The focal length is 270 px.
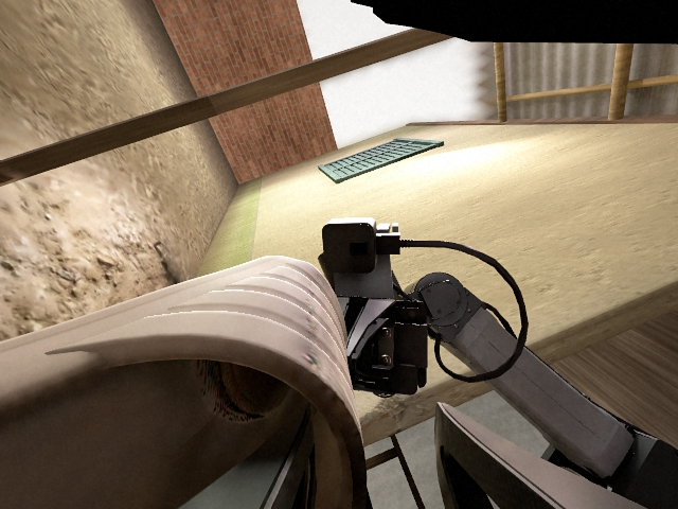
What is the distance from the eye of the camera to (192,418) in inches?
4.06

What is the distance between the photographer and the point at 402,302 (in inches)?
8.88

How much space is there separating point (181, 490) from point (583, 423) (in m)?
0.344

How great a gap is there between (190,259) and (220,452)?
167.4 cm

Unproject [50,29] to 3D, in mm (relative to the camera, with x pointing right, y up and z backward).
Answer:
(-1222, 953, -1156)

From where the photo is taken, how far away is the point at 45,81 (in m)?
1.001

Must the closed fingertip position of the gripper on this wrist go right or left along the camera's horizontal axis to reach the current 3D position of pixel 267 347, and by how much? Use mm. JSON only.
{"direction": "left", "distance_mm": 29}

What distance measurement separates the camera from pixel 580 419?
0.869 ft

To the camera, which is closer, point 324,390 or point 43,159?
point 324,390

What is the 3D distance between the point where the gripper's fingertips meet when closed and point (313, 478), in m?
0.024

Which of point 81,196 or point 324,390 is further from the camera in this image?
point 81,196

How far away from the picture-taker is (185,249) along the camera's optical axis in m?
1.576

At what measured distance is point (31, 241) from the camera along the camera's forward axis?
729mm

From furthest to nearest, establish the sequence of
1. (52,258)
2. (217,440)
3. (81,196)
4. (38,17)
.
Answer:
(38,17)
(81,196)
(52,258)
(217,440)

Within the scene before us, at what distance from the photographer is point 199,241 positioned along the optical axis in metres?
1.836

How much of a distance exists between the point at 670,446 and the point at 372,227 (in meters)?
0.346

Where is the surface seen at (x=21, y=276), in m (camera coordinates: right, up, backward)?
(-0.786, -0.054, -0.677)

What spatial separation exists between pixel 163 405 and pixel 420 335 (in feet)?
0.543

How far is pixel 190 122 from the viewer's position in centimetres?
65.3

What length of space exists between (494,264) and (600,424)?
0.210 meters

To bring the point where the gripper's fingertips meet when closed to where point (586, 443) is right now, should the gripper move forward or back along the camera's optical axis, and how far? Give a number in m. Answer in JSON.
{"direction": "forward", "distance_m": 0.168}

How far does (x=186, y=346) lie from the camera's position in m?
0.065

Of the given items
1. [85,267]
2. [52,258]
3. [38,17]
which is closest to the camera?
[52,258]

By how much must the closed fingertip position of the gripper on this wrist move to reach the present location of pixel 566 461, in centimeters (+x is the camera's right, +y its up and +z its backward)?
(24.5, -17.8, -21.8)

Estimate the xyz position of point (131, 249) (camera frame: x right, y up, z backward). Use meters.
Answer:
(-0.840, 0.019, -1.107)

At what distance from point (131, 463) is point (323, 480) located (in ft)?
0.226

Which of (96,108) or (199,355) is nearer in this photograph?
(199,355)
